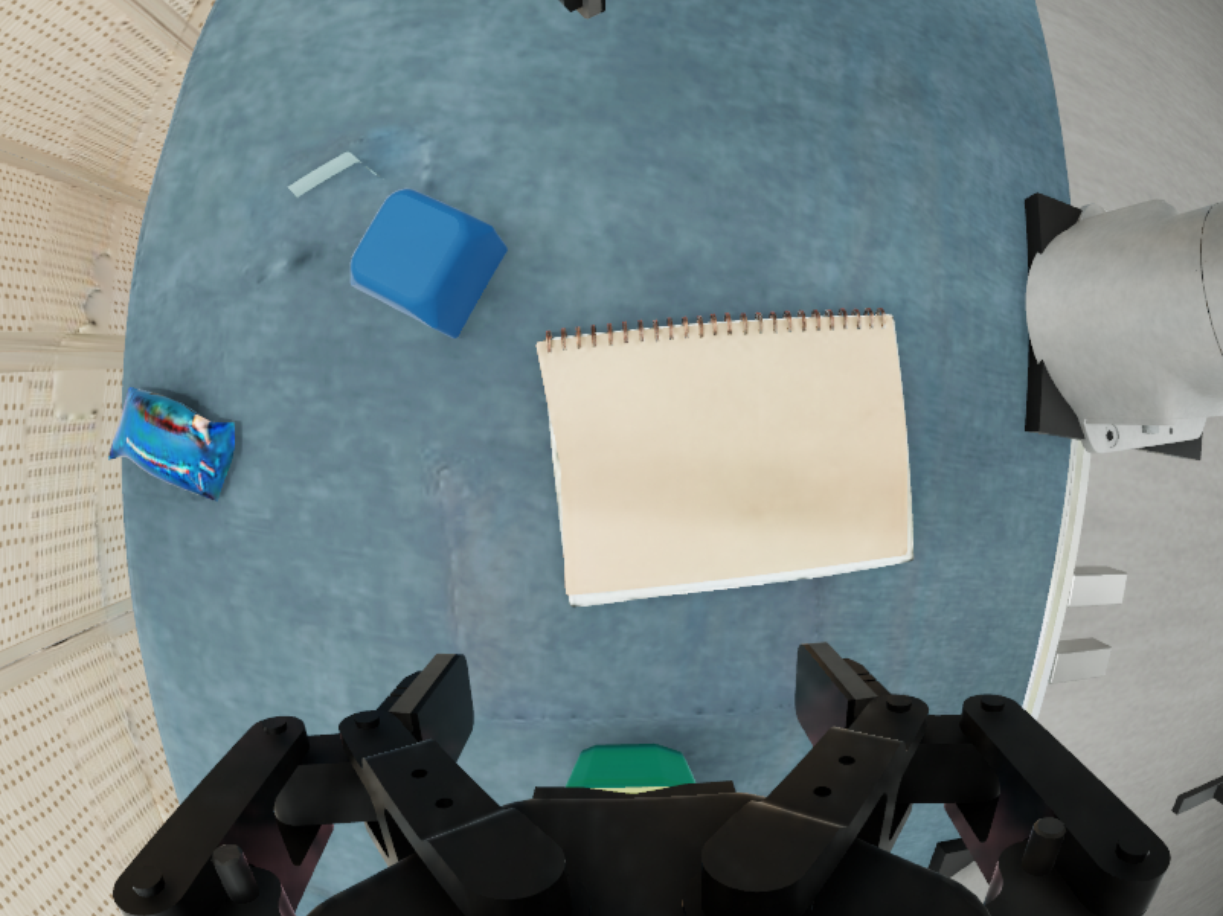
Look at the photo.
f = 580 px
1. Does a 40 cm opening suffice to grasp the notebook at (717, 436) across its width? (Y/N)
Y
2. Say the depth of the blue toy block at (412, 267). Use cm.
25.1
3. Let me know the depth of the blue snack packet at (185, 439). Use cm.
28.0
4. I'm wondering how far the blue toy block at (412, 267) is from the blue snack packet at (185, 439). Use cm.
20.3
